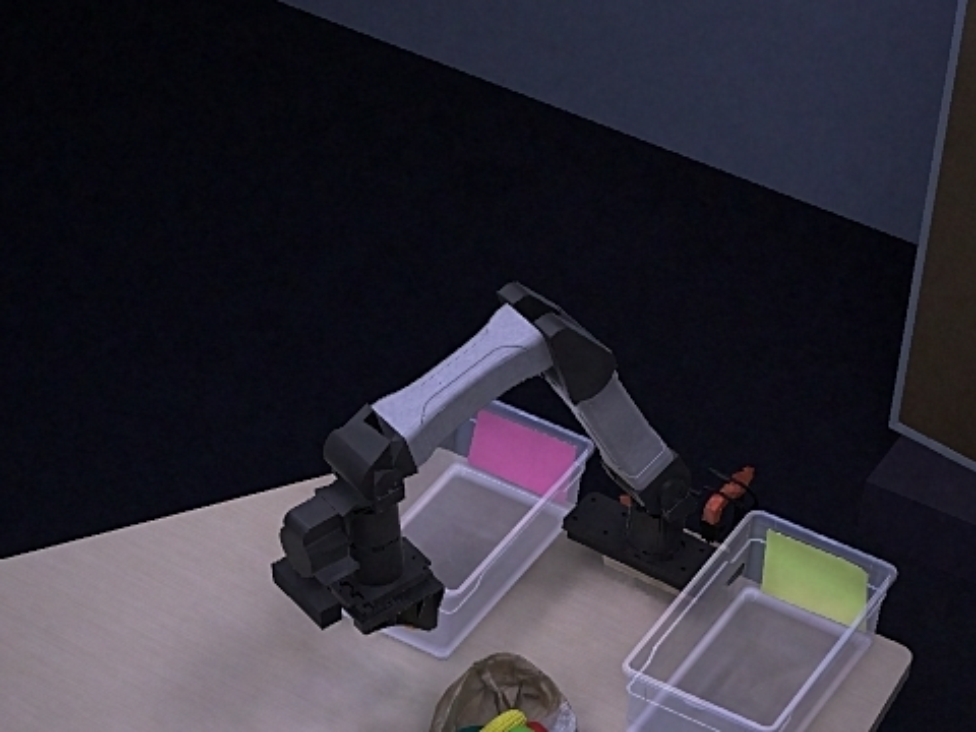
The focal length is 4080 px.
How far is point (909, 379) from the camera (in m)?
5.749
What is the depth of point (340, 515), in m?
4.071
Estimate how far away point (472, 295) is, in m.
6.117
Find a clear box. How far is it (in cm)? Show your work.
Pixel: (804, 606)
Endpoints: (683, 589), (827, 701)
Size in the image = sqrt((827 - 683)^2 + (701 - 589)^2) = 182 px
Physical size ≈ 19.5 cm
Distance = focal length * physical size / size in the image = 4080 * 19.5 / 182 = 437.1 cm
